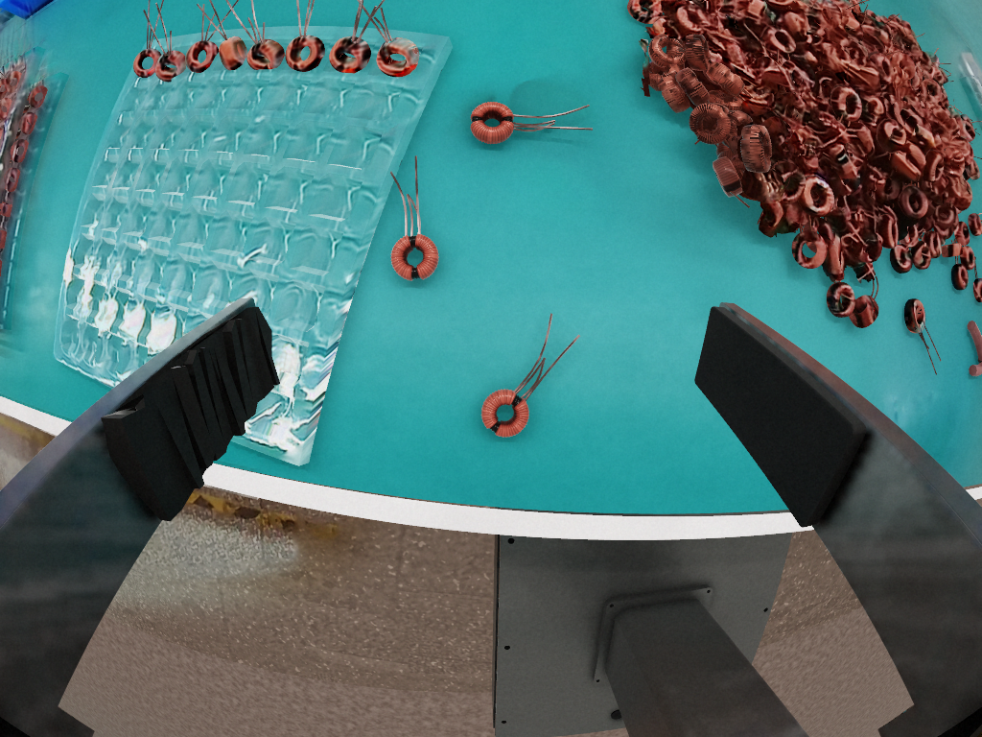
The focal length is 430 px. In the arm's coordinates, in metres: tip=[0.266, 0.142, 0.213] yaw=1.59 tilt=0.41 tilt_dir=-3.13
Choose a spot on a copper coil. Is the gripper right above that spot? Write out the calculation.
Copper coil: at (522, 419)
Where the gripper would land: (483, 339)
Offset right in the picture ≈ 0.022 m
Offset up in the picture ≈ -0.044 m
Picture right, in the arm's axes = (cos(yaw), sin(yaw)) = (cos(1.59), sin(1.59)) = (-0.019, 1.000)
Picture up, in the arm's axes = (-sin(yaw), cos(yaw)) = (-1.000, -0.019)
Move = offset right * picture right + offset up * picture up = 0.022 * (-0.019, 1.000) + (-0.044) * (-1.000, -0.019) = (0.044, 0.023) m
Goal = tip + move = (0.266, 0.142) + (0.044, 0.023) = (0.310, 0.165) m
Length of the move = sqrt(0.044^2 + 0.023^2) = 0.050 m
Lined up (within 0.02 m)? 0.050 >= 0.02, so no
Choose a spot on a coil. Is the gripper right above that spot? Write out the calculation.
Coil: at (361, 49)
Where the gripper would land: (483, 339)
Offset right in the picture ≈ -0.080 m
Offset up in the picture ≈ 0.183 m
Picture right, in the arm's axes = (cos(yaw), sin(yaw)) = (cos(1.59), sin(1.59)) = (-0.019, 1.000)
Picture up, in the arm's axes = (-sin(yaw), cos(yaw)) = (-1.000, -0.019)
Move = offset right * picture right + offset up * picture up = -0.080 * (-0.019, 1.000) + 0.183 * (-1.000, -0.019) = (-0.181, -0.083) m
Goal = tip + move = (0.266, 0.142) + (-0.181, -0.083) = (0.085, 0.059) m
Length of the move = sqrt((-0.181)^2 + (-0.083)^2) = 0.199 m
Lined up (within 0.02 m)? 0.199 >= 0.02, so no
